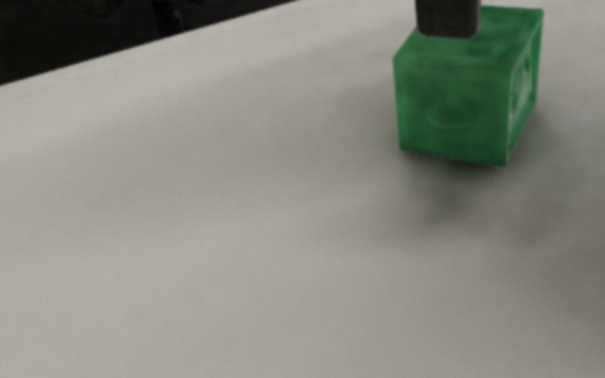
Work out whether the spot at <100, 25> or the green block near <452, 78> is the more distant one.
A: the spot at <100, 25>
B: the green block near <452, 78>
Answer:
A
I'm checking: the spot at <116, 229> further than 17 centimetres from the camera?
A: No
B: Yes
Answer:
B
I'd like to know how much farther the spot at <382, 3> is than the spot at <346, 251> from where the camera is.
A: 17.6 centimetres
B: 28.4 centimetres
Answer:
A
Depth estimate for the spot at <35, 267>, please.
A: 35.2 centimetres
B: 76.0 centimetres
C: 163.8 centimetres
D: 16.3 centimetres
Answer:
A
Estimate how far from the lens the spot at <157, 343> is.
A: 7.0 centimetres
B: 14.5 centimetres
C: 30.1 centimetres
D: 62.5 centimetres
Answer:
C
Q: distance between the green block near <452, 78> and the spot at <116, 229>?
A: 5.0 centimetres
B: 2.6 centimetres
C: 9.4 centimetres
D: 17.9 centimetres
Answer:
D
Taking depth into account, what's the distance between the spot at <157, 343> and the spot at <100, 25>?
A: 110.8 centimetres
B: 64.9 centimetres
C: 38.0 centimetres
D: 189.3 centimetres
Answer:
D
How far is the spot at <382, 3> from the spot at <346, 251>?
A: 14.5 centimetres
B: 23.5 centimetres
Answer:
B
